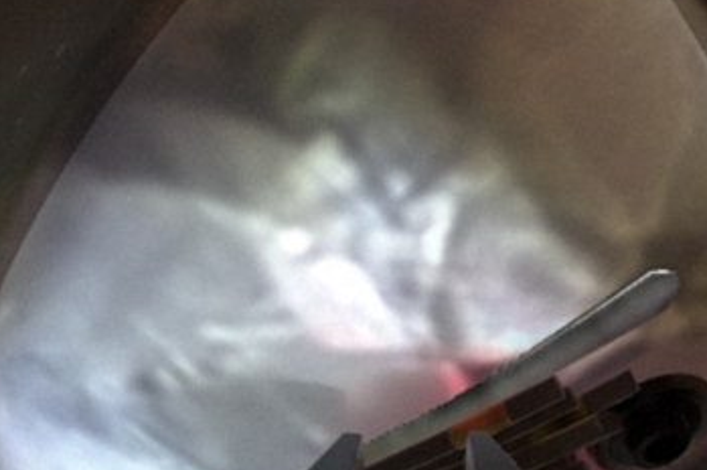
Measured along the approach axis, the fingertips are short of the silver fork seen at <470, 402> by 0.013 metres.
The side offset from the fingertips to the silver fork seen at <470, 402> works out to 0.013 metres right.
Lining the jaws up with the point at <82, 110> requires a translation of 0.067 metres left and 0.072 metres up.
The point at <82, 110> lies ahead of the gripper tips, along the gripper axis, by 0.014 metres.
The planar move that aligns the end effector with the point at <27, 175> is 0.084 metres left and 0.060 metres up.
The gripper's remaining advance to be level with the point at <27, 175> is 0.011 metres.
